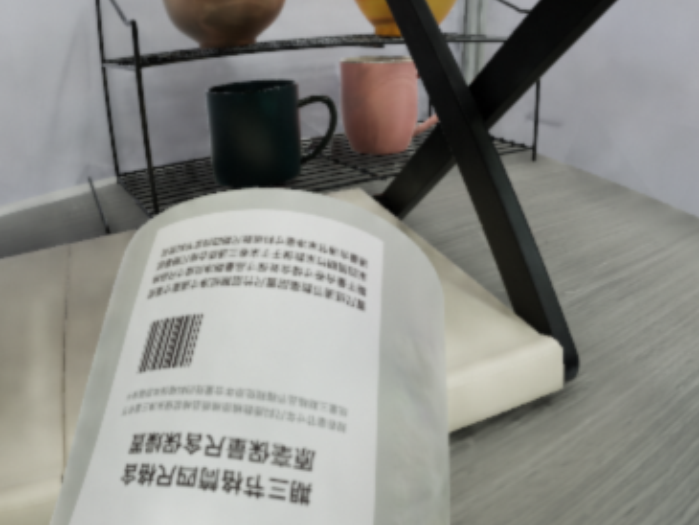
So how far away from us is pixel (533, 261) in this picture?
About 28.2 cm.

So how far away from us is pixel (142, 334) in this picture?
About 13.1 cm.

So how far away from us is the dark green mug located at (244, 142) in this picture?
About 48.4 cm.

So how far away from us is the black wire rack located at (136, 60) in this picture?
About 37.6 cm.

So how far away from us is pixel (447, 522) in this picture?
About 13.1 cm.

So how far away from us is pixel (246, 416) in this picture?
About 10.9 cm.

Please determine whether pixel (67, 409) is closer to the camera than pixel (370, 253). Yes or no?
no

